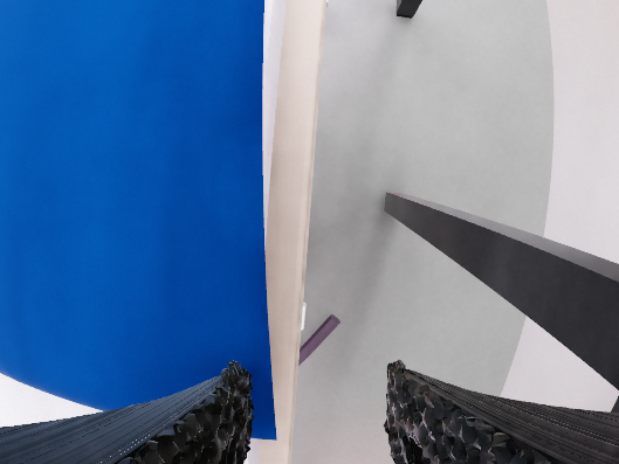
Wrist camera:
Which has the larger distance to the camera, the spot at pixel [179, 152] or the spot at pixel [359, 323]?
The spot at pixel [359, 323] is farther.
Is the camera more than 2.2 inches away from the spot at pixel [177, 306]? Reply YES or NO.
YES
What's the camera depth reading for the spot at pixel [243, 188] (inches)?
It's roughly 2.9 inches from the lens.
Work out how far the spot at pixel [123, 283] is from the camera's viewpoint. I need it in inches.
3.1 inches, roughly.
